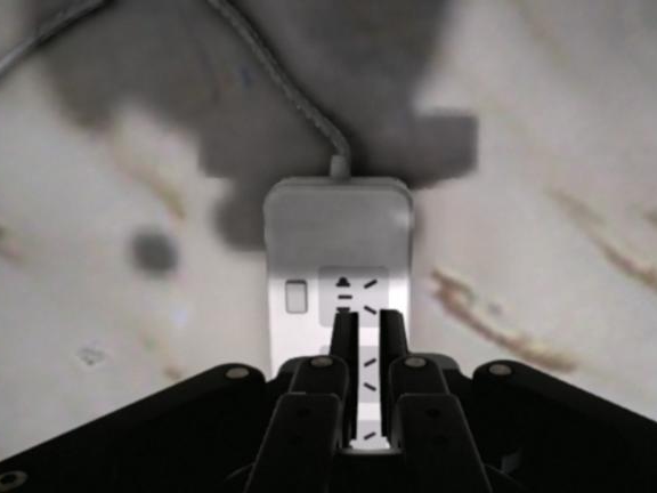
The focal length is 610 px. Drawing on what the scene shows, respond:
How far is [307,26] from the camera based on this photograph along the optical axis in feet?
0.99

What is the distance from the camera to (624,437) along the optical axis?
103 mm

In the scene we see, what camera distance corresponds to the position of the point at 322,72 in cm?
30.7

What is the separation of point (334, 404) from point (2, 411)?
0.32 m

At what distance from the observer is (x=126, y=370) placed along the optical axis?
13.98 inches

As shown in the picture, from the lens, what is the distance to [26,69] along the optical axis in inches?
12.49

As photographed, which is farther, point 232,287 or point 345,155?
point 232,287

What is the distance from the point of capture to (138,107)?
318mm

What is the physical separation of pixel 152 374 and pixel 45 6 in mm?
200

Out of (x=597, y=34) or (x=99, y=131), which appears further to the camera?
(x=99, y=131)

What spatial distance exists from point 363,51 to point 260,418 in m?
0.22

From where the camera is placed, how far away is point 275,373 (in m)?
0.32

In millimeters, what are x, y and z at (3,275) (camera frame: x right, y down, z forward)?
(-177, 16, 346)

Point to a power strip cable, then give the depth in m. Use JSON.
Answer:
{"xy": [65, 14], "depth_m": 0.303}

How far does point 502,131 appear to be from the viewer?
1.007ft

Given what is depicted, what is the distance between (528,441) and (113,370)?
10.96 inches

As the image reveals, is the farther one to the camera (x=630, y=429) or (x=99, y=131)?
(x=99, y=131)

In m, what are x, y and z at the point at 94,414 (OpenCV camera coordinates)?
(-0.136, 0.098, 0.364)
